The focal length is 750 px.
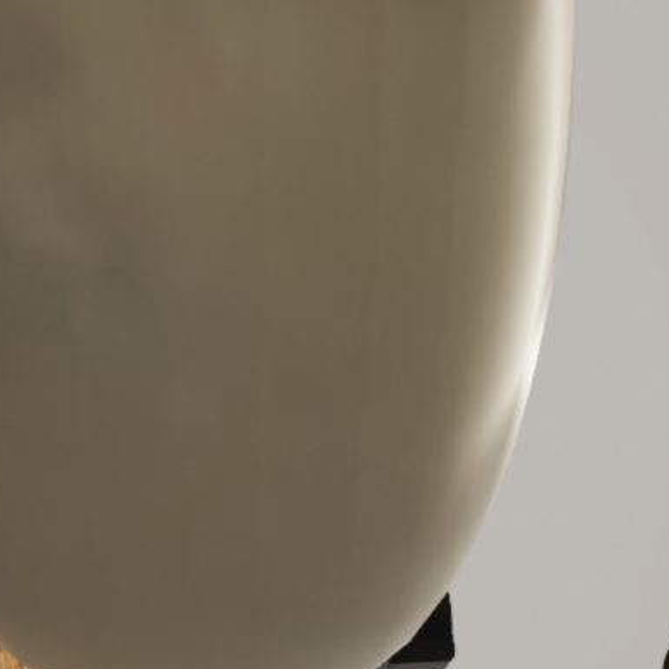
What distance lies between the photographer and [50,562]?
6.5cm

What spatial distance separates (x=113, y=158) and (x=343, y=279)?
0.019m

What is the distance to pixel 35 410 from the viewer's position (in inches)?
2.30

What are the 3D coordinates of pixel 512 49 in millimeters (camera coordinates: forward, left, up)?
(65, -14, 23)

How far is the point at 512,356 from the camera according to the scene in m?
0.074

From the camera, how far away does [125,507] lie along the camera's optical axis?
62 millimetres

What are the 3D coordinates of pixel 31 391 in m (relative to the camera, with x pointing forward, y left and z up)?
(0.058, 0.025, -0.005)

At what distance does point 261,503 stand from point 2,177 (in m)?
0.033

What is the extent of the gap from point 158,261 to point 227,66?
1.5 centimetres

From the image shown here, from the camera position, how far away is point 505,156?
66 mm

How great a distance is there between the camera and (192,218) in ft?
0.184

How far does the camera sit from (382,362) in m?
0.062

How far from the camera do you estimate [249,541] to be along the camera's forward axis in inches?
2.56

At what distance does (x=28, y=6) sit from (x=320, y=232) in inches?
1.05

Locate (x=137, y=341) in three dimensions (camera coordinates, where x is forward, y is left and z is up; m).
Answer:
(0.057, 0.015, -0.001)

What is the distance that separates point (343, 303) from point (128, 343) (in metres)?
0.017

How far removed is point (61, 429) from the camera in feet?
0.193
